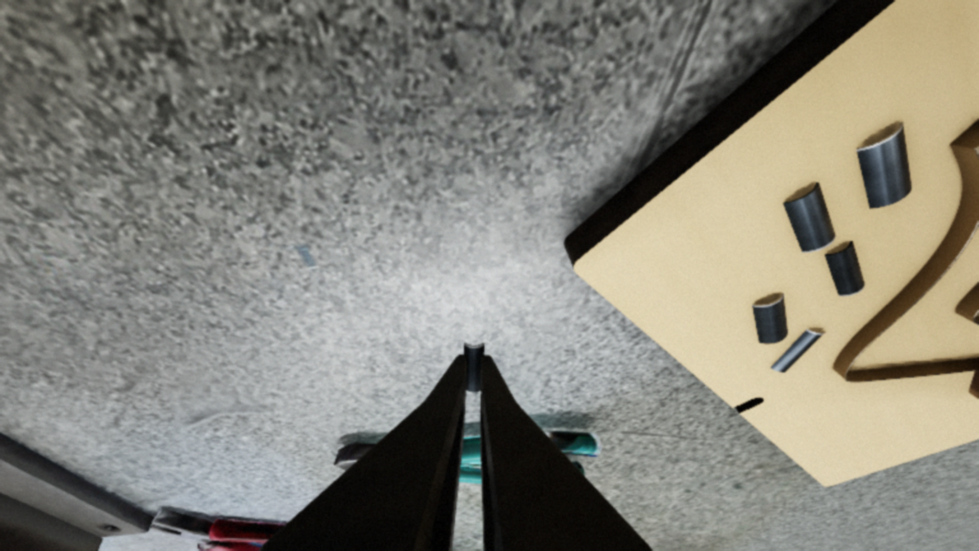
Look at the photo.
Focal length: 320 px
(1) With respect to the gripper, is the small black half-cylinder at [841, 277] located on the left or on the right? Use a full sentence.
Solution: The side of the gripper that the small black half-cylinder at [841, 277] is on is the right.
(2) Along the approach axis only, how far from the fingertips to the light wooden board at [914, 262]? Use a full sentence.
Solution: Along the gripper's pointing direction, the light wooden board at [914, 262] lies ahead of the fingertips by 16 millimeters.
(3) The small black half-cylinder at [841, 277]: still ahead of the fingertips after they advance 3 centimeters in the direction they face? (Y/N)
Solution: N.
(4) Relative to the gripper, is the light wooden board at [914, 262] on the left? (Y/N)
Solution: N.
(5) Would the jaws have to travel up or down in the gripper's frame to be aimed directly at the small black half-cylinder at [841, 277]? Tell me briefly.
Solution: It's up in the gripper's frame.
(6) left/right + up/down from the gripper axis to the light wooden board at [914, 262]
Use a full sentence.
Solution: Move the gripper 157 millimeters to the right and 34 millimeters up.
